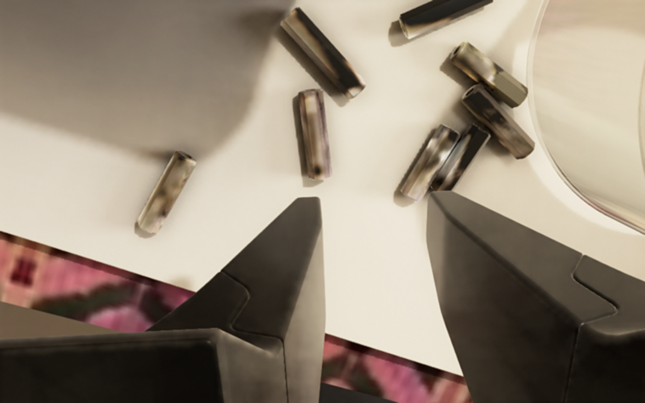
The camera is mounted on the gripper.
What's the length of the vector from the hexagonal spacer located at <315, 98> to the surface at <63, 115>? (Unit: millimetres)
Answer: Estimated: 67 millimeters.
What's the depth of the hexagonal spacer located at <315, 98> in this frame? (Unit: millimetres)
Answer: That's 160 millimeters.
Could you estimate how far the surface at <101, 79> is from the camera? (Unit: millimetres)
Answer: Close to 163 millimeters.
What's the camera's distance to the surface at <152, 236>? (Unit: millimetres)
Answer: Looks like 176 millimeters.
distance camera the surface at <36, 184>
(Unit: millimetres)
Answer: Its depth is about 171 millimeters.
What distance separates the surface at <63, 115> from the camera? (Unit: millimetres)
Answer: The depth is 166 millimeters.
